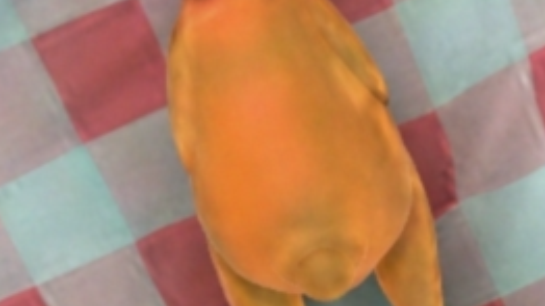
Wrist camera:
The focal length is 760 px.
The segment joining the orange rubber chicken seen at column 344, row 188 and point column 306, row 227 has a length of 1.6 cm.
Looking at point column 358, row 177 and point column 90, row 159, what sits nearer the lens is point column 358, row 177.
Measured from the camera, the farther of point column 182, row 284 and the orange rubber chicken seen at column 344, row 188 is point column 182, row 284.
As far as I can tell, point column 229, row 53 is 21.8 cm from the camera.
As the crow flies, point column 90, row 159 to point column 506, row 80 is 15.4 cm.
Ranking point column 433, row 157 and point column 306, row 227 by depth, the farther comes out as point column 433, row 157.
